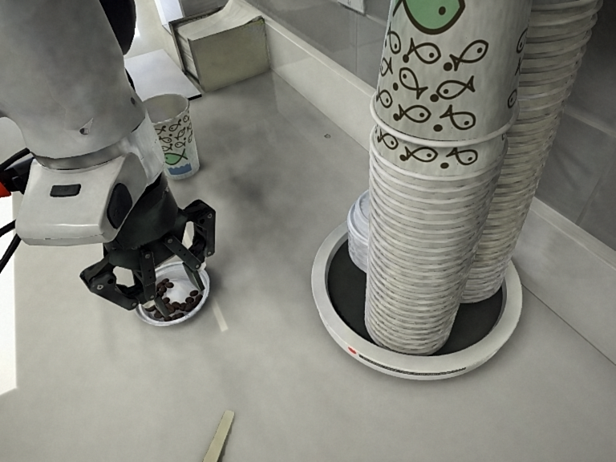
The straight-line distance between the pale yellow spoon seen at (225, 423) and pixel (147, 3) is 1410 mm.
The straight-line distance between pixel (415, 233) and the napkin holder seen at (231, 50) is 729 mm.
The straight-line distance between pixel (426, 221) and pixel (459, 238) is 31 mm.
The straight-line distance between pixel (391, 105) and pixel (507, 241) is 215 mm.
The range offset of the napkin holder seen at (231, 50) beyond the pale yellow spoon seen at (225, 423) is 464 mm.
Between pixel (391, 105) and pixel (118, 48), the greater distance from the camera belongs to pixel (118, 48).
